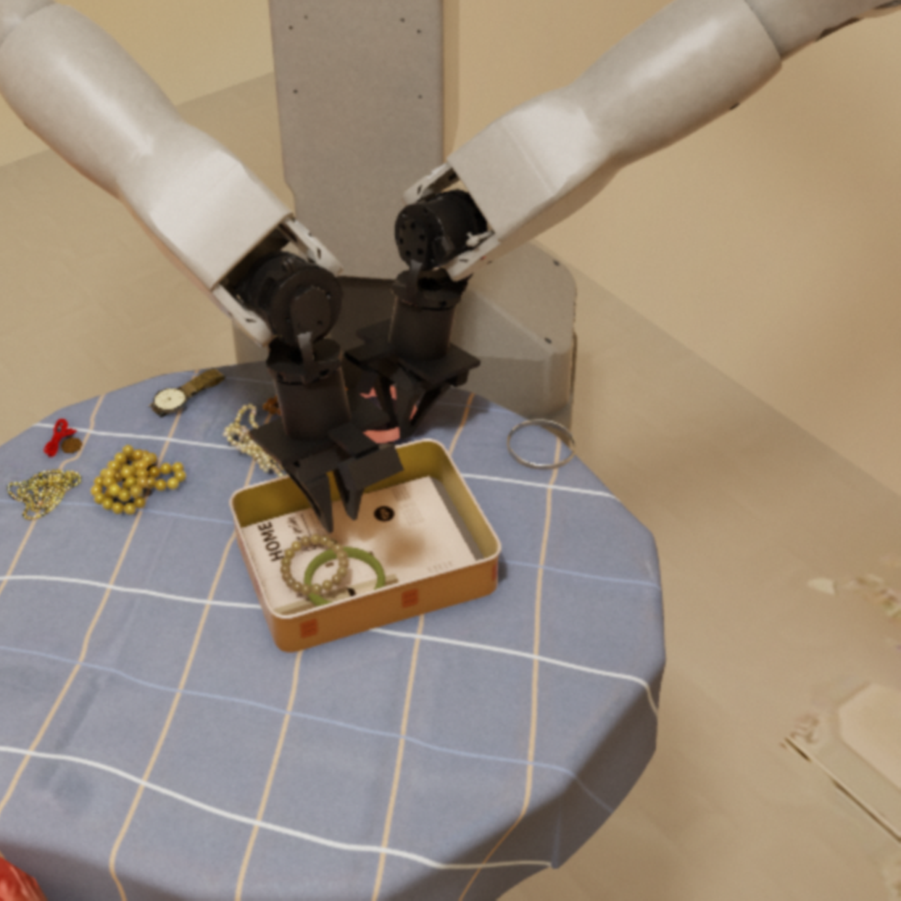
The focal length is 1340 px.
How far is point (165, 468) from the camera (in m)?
1.288
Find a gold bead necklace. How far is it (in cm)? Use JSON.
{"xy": [124, 494], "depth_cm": 125.2}
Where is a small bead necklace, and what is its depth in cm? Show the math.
Location: (37, 484)
Edge pixels: (21, 501), (81, 481)
Apparent size = sqrt((81 - 21)^2 + (501 - 481)^2) = 63 px
Actual size ≈ 6.0 cm
Depth = focal length * actual size / apparent size = 1340 * 6.0 / 63 = 127.6 cm
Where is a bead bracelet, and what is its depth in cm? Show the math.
Location: (287, 553)
Edge pixels: (285, 582), (343, 547)
Apparent size = sqrt((343 - 285)^2 + (582 - 547)^2) = 68 px
Actual size ≈ 5.9 cm
Depth = focal length * actual size / apparent size = 1340 * 5.9 / 68 = 116.3 cm
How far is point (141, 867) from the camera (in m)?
0.961
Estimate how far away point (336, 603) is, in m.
1.093
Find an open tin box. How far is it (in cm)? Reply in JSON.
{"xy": [471, 529], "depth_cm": 119.9}
